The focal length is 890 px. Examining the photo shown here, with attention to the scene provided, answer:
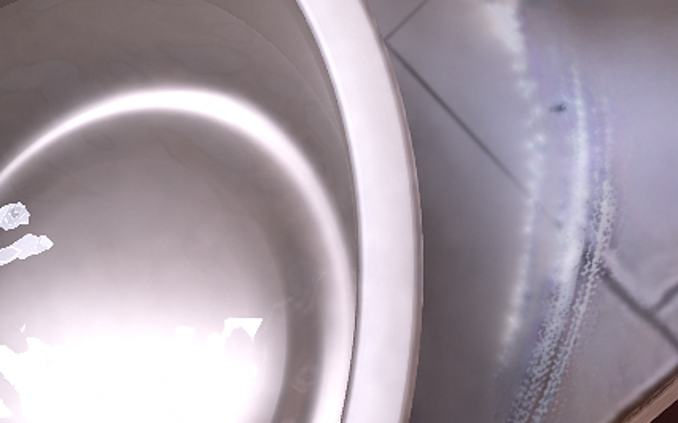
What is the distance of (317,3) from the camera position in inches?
8.34

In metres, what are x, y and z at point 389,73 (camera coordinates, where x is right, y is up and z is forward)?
(0.011, 0.030, 0.199)

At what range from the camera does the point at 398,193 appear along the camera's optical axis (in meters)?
0.190

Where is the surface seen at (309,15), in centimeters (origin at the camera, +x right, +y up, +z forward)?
(-0.7, 4.6, 21.3)

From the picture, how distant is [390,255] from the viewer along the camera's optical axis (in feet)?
0.614

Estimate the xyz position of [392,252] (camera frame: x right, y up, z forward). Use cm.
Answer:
(1.1, -0.9, 18.7)

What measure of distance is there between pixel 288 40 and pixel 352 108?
6.6 cm

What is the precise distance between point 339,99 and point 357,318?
0.166ft

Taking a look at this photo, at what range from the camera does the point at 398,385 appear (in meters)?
0.179

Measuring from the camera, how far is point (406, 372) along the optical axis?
0.179 meters

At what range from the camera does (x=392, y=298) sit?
184 mm

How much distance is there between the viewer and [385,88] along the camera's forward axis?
7.79 inches

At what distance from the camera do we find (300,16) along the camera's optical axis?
0.220 metres

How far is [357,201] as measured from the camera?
0.642 ft

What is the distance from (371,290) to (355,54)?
54 millimetres

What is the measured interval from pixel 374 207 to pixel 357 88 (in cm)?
2.9
